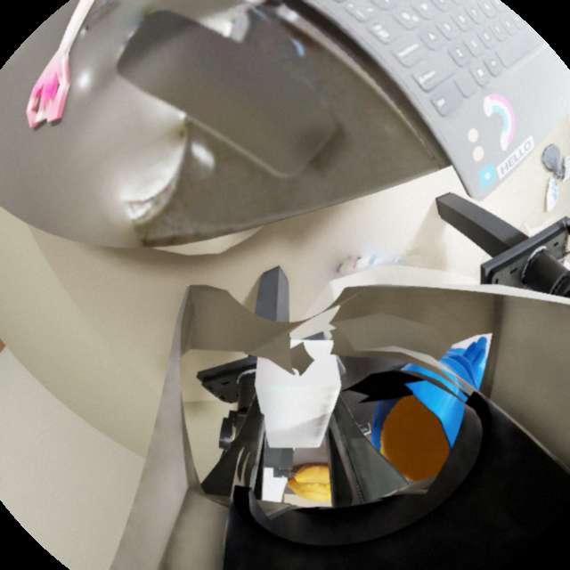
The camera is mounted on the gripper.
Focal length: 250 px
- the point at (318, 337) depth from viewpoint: 31.5cm
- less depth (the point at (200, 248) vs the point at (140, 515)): the point at (140, 515)
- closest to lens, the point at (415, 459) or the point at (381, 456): the point at (381, 456)
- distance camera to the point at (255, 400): 10.0cm
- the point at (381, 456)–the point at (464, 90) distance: 20.9cm
